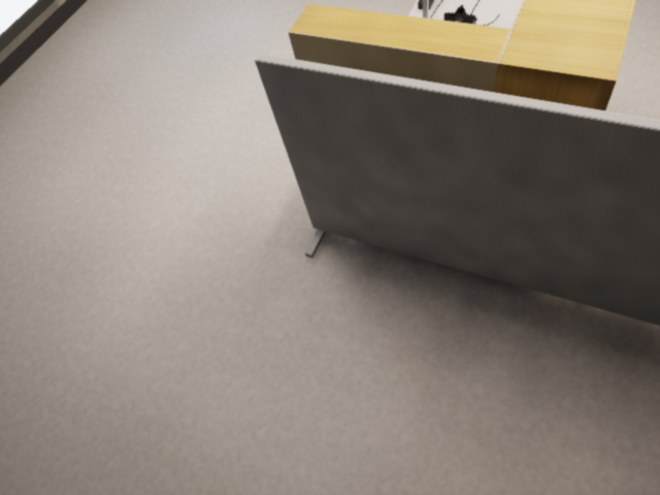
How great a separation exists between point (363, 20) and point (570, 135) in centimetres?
75.2

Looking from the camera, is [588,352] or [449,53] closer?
[449,53]

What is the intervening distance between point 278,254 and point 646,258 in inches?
60.86

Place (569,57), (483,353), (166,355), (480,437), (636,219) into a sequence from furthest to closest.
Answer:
(166,355), (483,353), (480,437), (636,219), (569,57)

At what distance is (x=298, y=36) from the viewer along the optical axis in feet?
5.67

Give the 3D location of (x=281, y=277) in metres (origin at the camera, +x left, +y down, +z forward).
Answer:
(0.230, 0.144, 2.478)

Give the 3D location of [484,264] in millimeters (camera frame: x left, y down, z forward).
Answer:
(-648, 72, 2184)

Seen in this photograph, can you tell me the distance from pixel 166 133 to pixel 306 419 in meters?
1.93

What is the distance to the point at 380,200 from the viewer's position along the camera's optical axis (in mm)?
2111

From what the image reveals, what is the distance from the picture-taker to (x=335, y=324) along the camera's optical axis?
230.3 cm

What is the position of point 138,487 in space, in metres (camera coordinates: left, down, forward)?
(0.749, 0.940, 2.078)

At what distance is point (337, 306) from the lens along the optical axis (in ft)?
7.70

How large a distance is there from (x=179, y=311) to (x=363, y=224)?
0.95m

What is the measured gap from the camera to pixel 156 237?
273.8 centimetres

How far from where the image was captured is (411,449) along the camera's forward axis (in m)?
1.98

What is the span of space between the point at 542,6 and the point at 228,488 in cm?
200.6

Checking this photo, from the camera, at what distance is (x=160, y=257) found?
2665mm

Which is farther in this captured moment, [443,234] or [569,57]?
[443,234]

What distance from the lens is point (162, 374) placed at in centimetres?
231.8

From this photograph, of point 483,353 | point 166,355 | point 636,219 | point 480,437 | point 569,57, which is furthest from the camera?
point 166,355

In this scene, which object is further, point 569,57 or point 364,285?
point 364,285

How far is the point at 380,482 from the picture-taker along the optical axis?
1.93 meters

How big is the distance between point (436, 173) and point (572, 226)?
0.49 meters
